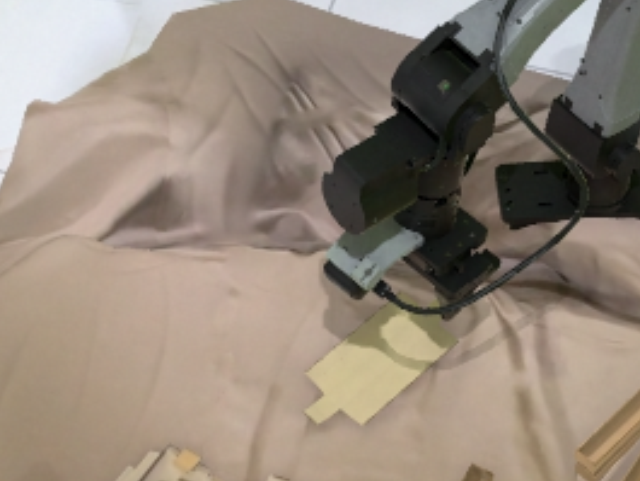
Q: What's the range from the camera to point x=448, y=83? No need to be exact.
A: 137 centimeters
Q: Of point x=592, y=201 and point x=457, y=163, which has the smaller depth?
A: Point x=457, y=163
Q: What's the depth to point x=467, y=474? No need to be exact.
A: 158 centimeters
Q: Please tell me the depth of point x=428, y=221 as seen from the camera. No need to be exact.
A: 149 centimeters
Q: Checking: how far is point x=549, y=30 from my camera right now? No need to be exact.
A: 140 centimeters
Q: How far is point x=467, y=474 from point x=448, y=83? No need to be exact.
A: 40 centimeters
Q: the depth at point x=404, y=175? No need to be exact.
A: 141 centimeters
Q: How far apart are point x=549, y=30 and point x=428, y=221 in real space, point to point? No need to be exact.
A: 20 centimeters
